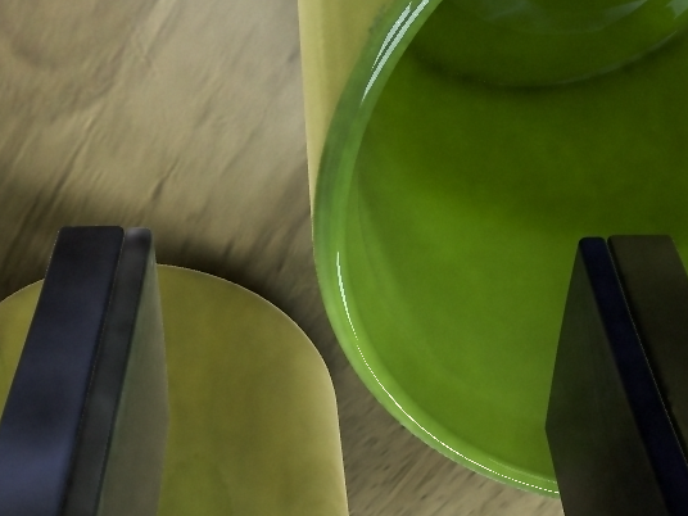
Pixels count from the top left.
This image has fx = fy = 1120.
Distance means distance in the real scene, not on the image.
How far apart, point to point, are the spot at (100, 380) and the spot at (144, 478)?
13 mm

Is the spot at (324, 266) located more distant from the camera compared to the spot at (100, 380)?
yes

Which is more close to camera, the spot at (213, 313) or the spot at (80, 268)?
the spot at (80, 268)

Camera-to-spot at (638, 207) range?
175 mm

